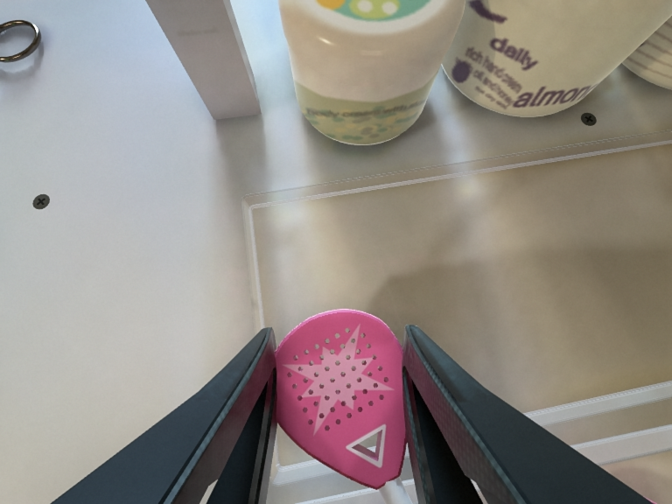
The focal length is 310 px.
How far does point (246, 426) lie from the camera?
8.3 centimetres

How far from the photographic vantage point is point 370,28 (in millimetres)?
103

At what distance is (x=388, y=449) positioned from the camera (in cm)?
8.7

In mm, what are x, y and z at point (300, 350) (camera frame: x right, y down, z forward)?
(-11, 30, 94)

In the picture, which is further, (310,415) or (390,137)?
(390,137)

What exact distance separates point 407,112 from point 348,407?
4.81 inches

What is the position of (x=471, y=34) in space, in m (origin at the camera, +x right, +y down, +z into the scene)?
(0.061, -0.098, 0.139)

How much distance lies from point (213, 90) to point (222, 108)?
1.2 centimetres

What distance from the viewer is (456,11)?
4.25 inches

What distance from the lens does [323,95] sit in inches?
5.06

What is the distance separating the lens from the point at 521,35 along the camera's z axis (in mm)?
123

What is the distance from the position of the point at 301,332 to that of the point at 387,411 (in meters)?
0.034

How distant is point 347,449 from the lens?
0.286 ft

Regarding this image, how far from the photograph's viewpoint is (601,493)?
0.039 m

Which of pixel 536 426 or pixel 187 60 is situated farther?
pixel 187 60

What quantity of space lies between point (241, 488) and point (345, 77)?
0.130 m

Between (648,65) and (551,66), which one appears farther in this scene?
(648,65)
